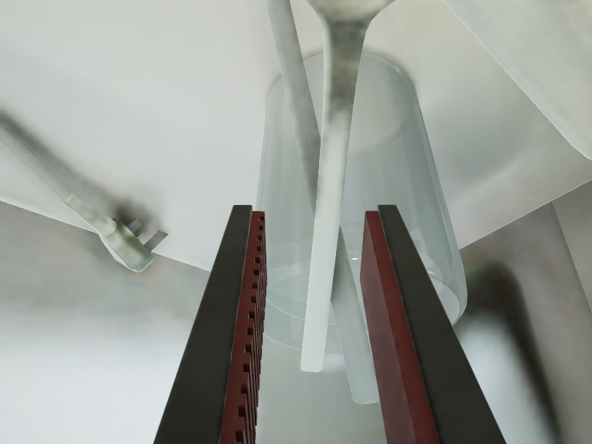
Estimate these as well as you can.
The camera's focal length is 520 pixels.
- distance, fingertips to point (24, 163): 20 centimetres.
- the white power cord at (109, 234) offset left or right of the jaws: Left: 12 centimetres.
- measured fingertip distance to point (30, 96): 19 centimetres.
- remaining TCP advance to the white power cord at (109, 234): 15 centimetres.
